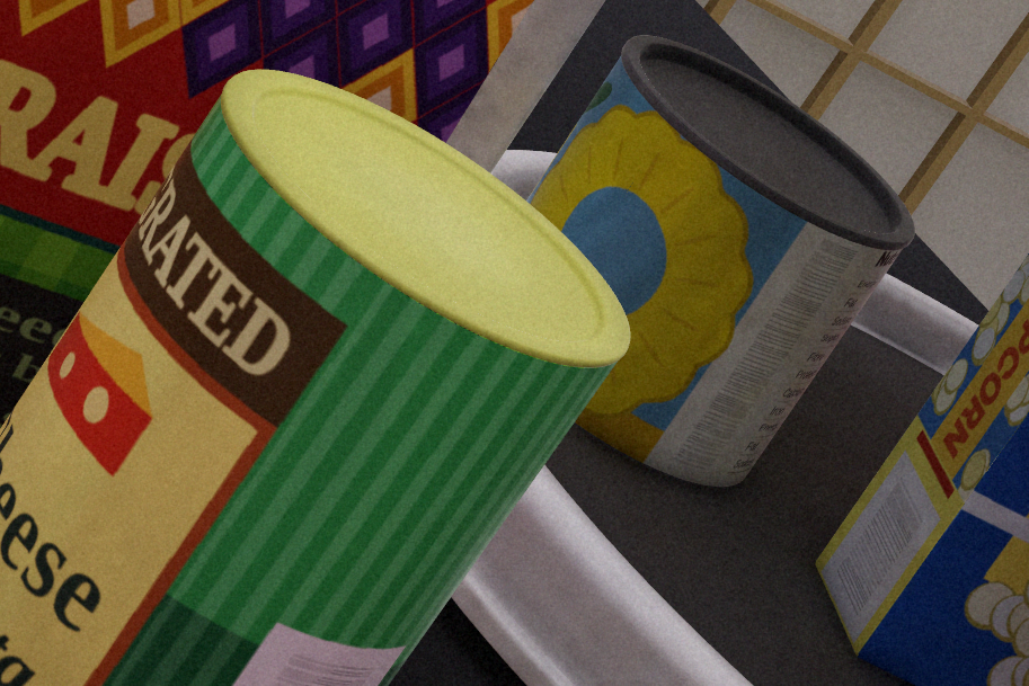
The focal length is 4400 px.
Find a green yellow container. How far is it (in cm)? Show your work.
Pixel: (262, 310)
Opposite edges: (55, 345), (447, 602)
Apparent size = √((447 − 55)² + (602 − 345)²) = 469 px
Actual size ≈ 6.3 cm
Distance = focal length × actual size ÷ apparent size = 4400 × 6.3 ÷ 469 = 59.1 cm
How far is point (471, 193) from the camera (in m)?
0.611
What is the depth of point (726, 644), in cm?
76.0
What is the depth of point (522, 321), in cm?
57.7
